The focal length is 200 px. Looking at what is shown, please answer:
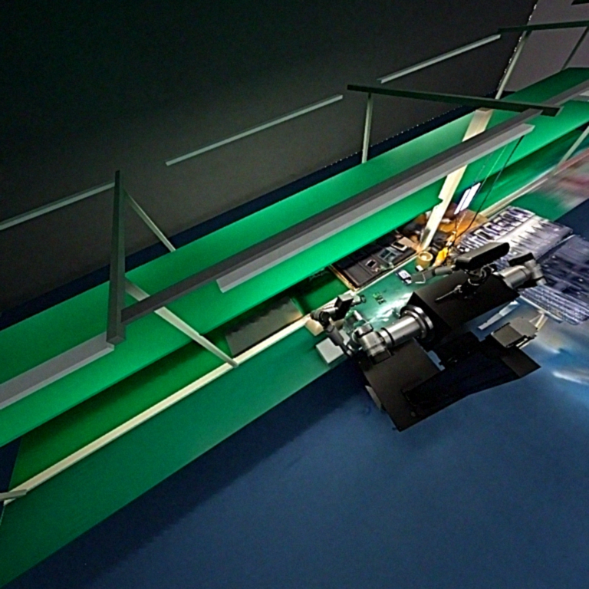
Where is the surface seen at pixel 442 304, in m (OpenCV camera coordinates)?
(0.534, 0.037, 0.726)

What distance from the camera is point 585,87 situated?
80.6 centimetres

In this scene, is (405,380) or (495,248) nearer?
(495,248)

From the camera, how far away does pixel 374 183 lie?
1.417 m

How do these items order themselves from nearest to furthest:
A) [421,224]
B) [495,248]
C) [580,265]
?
[495,248] → [580,265] → [421,224]

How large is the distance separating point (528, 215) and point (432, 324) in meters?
1.403

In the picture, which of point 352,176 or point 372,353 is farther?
point 352,176

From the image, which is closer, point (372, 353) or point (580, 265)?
point (372, 353)

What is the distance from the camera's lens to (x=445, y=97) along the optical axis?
980 mm

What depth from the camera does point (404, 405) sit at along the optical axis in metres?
1.374

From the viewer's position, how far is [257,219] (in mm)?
1394

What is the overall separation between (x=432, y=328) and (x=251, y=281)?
817 mm

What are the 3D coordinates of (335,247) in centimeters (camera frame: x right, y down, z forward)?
(22.7, -26.1, 111.5)

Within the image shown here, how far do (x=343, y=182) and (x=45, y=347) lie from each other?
2.026 m

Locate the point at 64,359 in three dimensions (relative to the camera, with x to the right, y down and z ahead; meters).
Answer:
(-0.531, 0.150, 0.467)

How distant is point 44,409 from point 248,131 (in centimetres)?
171.3

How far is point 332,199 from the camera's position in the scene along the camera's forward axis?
4.567ft

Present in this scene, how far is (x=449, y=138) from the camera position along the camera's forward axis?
5.319ft

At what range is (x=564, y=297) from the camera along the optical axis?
3.586 feet

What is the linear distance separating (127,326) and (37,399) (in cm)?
42.2

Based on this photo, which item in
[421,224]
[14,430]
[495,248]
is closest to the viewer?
[495,248]

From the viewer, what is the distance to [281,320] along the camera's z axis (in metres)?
1.385

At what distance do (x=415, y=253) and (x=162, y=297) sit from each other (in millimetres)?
1649
